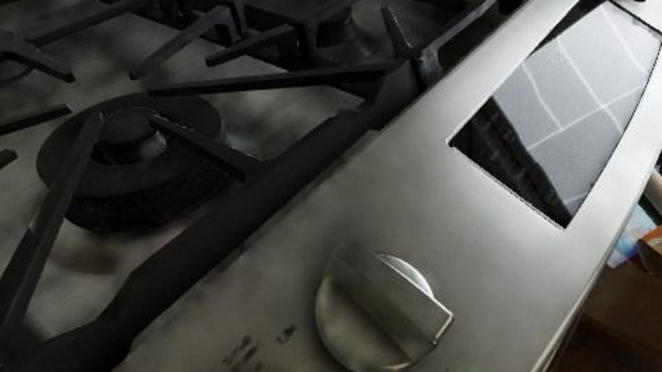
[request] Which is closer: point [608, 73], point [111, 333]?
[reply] point [111, 333]
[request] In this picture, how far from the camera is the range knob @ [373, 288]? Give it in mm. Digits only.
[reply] 168
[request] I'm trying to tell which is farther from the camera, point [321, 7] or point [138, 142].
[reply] point [321, 7]
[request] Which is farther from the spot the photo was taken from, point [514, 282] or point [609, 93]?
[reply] point [609, 93]
